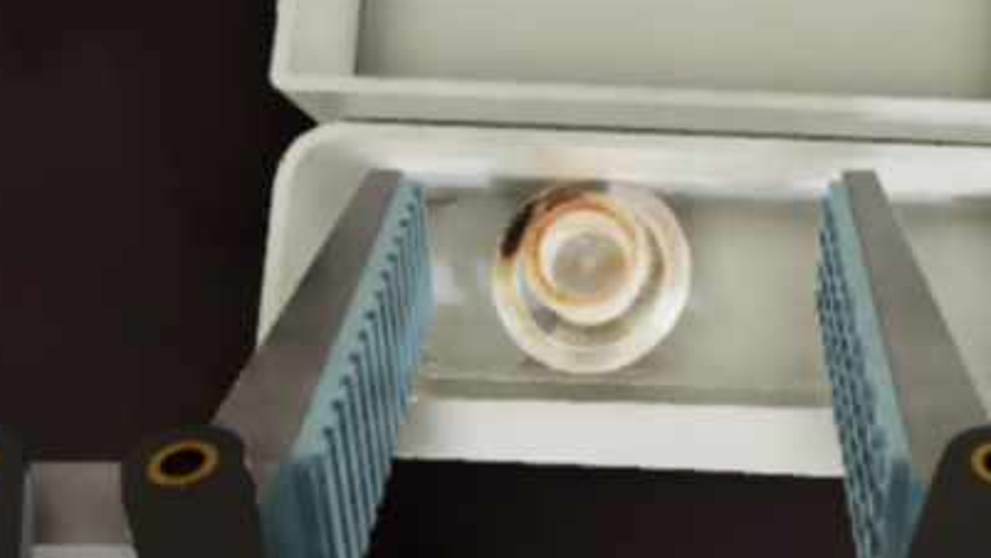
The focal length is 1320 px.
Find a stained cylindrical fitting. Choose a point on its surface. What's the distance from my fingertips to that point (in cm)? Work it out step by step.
Where the fingertips would meet: at (623, 238), depth: about 19.0 cm
Stained cylindrical fitting: at (601, 299), depth: about 19.3 cm
Ahead = object depth - fingertip depth = 19.3 - 19.0 = 0.3 cm
Right of the fingertips: about -0.3 cm
Down from the fingertips: about 0.9 cm
Straight-line distance = sqrt(ahead^2 + right^2 + down^2) = sqrt(0.3^2 + (-0.3)^2 + 0.9^2) = 1.0 cm
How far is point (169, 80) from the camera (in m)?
0.236
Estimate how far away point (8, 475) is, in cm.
11.8
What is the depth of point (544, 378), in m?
0.214
